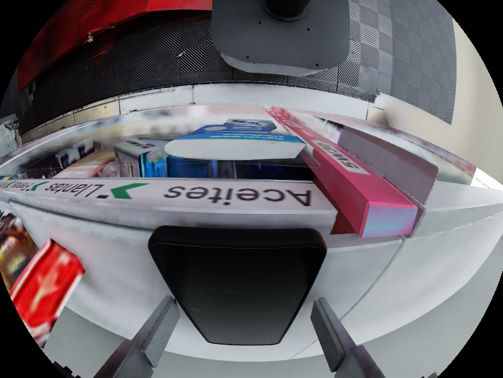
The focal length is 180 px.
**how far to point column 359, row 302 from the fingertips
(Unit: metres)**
0.110 metres

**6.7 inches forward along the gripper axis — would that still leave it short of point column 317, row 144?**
No

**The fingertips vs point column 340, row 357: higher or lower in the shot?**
Higher

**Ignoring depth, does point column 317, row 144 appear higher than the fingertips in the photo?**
Yes

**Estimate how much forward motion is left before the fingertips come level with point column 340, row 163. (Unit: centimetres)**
2.9 centimetres

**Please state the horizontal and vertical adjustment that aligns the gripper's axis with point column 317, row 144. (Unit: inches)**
Right 2.7 inches / up 4.6 inches

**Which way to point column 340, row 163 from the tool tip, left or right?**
Right

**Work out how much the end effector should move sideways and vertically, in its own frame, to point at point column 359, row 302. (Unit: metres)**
Right 0.104 metres / down 0.026 metres

